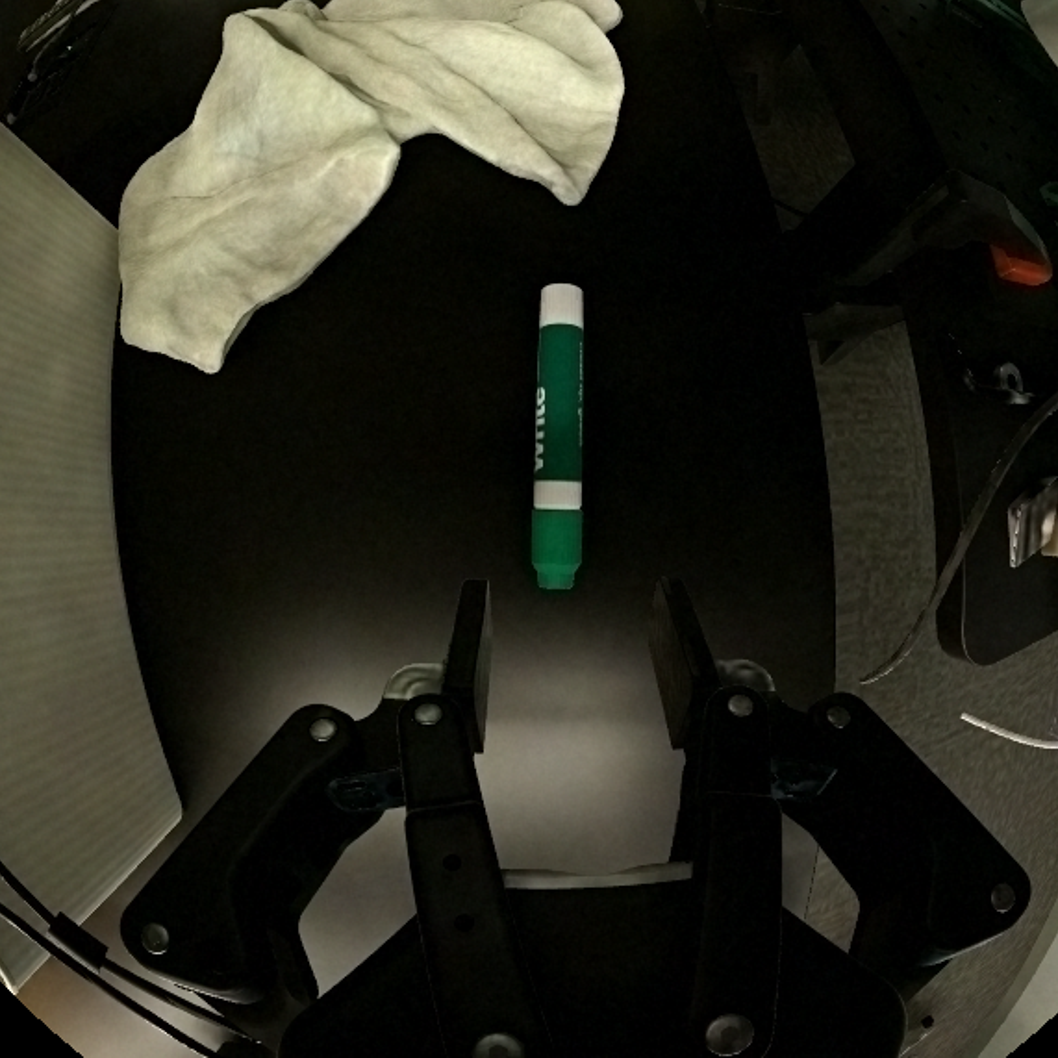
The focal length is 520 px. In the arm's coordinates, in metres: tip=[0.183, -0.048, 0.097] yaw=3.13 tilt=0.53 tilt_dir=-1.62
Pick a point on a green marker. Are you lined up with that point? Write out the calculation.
Green marker: at (566, 458)
Where the gripper would land: (561, 570)
Offset right in the image ≈ 0.002 m
Offset up in the image ≈ 0.043 m
Image right, in the arm's axes = (cos(yaw), sin(yaw)) = (cos(3.13), sin(3.13)) = (-1.000, 0.012)
Image up, in the arm's axes = (-sin(yaw), cos(yaw)) = (-0.012, -1.000)
Move = offset right × image right + offset up × image up = 0.002 × (-1.000, 0.012) + 0.043 × (-0.012, -1.000) = (-0.003, -0.043) m
Goal = tip + move = (0.183, -0.048) + (-0.003, -0.043) = (0.180, -0.091) m
Length of the move = √((-0.003)² + (-0.043)²) = 0.043 m
Lined up (within 0.02 m)? 0.043 ≥ 0.02, so no
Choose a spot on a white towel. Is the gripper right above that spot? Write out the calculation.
White towel: at (312, 106)
Where the gripper would land: (561, 570)
Offset right in the image ≈ -0.118 m
Offset up in the image ≈ 0.212 m
Image right, in the arm's axes = (cos(yaw), sin(yaw)) = (cos(3.13), sin(3.13)) = (-1.000, 0.012)
Image up, in the arm's axes = (-sin(yaw), cos(yaw)) = (-0.012, -1.000)
Move = offset right × image right + offset up × image up = -0.118 × (-1.000, 0.012) + 0.212 × (-0.012, -1.000) = (0.115, -0.213) m
Goal = tip + move = (0.183, -0.048) + (0.115, -0.213) = (0.298, -0.261) m
Length of the move = √(0.115² + (-0.213)²) = 0.242 m
Lined up (within 0.02 m)? 0.242 ≥ 0.02, so no
